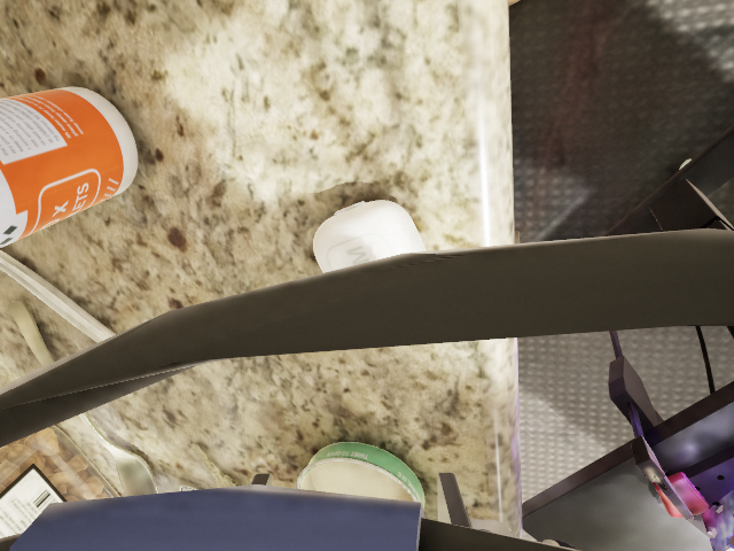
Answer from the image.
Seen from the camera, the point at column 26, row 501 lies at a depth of 0.316 m.
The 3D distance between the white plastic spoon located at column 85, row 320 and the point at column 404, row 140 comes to 0.217 m.
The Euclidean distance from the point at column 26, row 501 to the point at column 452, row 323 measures 0.391 m.
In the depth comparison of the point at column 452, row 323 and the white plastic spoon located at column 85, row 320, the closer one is the point at column 452, row 323.
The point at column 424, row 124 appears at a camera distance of 0.190 m.
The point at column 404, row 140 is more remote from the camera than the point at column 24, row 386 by 0.163 m.
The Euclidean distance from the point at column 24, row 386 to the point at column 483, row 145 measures 0.179 m.
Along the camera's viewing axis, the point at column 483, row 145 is 0.189 m out.
